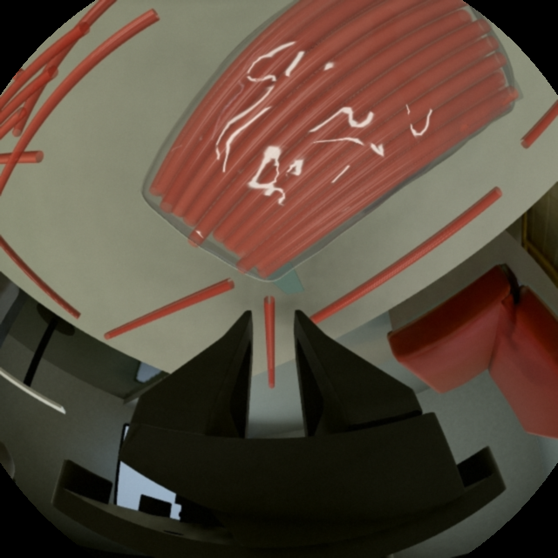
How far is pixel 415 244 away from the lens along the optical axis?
3.78 inches

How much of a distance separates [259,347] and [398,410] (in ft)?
0.40

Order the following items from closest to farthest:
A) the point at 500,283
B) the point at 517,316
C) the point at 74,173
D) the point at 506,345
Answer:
1. the point at 74,173
2. the point at 517,316
3. the point at 500,283
4. the point at 506,345

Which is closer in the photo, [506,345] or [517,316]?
[517,316]

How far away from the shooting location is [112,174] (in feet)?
0.22

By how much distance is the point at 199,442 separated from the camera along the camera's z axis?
3.4 centimetres

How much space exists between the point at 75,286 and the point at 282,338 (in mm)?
142

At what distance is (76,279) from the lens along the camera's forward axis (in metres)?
0.10

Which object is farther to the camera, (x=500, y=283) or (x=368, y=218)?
(x=500, y=283)

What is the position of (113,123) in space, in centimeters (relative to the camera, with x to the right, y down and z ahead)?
(-5.8, -5.5, 5.3)

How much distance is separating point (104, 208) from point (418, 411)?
0.13m

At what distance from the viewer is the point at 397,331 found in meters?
0.78

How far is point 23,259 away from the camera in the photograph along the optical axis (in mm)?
86

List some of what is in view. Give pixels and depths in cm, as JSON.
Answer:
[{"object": "loose red straw", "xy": [55, 296], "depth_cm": 10.7}]

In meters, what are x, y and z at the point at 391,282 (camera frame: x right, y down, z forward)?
(0.060, 0.002, 0.113)

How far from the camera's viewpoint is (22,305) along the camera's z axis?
0.29m

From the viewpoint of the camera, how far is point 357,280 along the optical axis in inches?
4.37

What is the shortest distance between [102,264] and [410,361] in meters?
0.90
